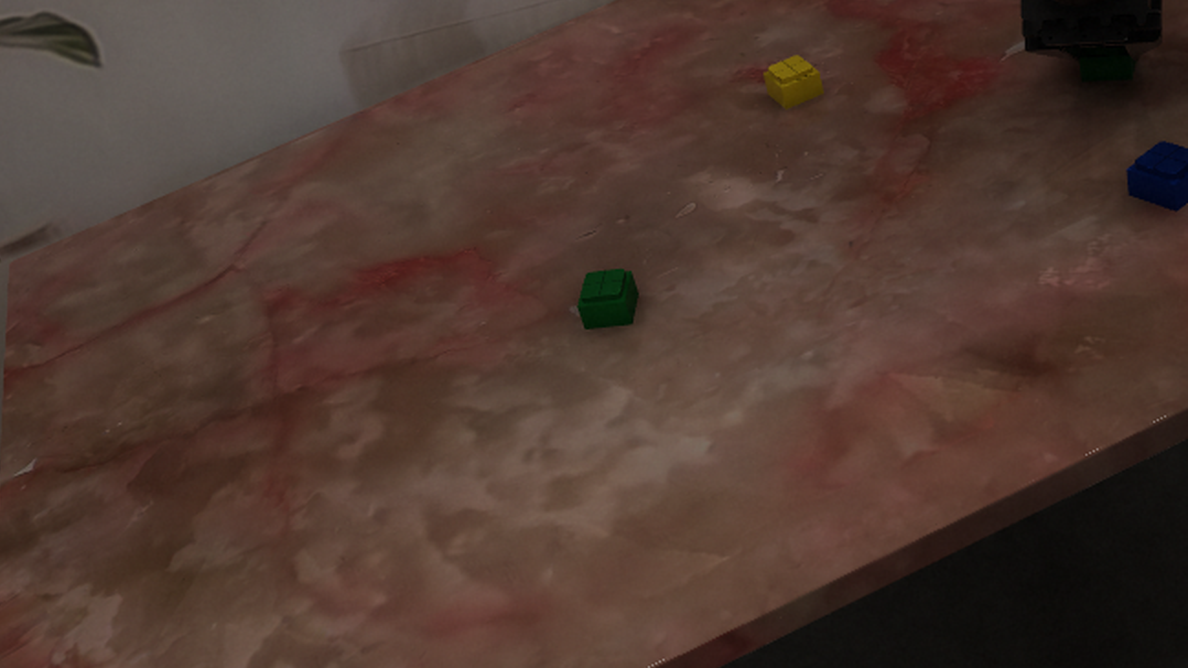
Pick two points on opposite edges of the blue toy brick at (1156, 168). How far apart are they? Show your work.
Physical size ≈ 3.6 cm
Edges: (1156, 145), (1156, 204)
Size in the image = 204 − 145 = 59 px
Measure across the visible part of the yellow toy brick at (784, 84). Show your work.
Physical size ≈ 4.4 cm
Edges: (767, 92), (817, 70)
Size in the image = √((817 − 767)² + (92 − 70)²) = 55 px
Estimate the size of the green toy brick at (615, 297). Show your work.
Physical size ≈ 4.1 cm
Edges: (578, 301), (638, 295)
Size in the image = √((638 − 578)² + (301 − 295)²) = 60 px
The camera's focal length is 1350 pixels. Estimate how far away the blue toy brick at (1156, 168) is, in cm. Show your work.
Depth = focal length × physical size / size in the image = 1350 × 3.6 / 59 = 82.4 cm
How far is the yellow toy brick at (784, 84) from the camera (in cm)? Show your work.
Depth = focal length × physical size / size in the image = 1350 × 4.4 / 55 = 108.0 cm
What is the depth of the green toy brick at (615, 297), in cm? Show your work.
Depth = focal length × physical size / size in the image = 1350 × 4.1 / 60 = 92.2 cm
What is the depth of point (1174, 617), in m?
1.390
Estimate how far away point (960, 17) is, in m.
1.049
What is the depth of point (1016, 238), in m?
0.810
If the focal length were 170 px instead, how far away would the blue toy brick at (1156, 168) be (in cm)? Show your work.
Depth = focal length × physical size / size in the image = 170 × 3.6 / 59 = 10.4 cm
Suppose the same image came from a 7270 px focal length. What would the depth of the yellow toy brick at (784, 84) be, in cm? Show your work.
Depth = focal length × physical size / size in the image = 7270 × 4.4 / 55 = 581.6 cm
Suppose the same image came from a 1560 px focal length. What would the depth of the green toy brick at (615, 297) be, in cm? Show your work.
Depth = focal length × physical size / size in the image = 1560 × 4.1 / 60 = 106.6 cm
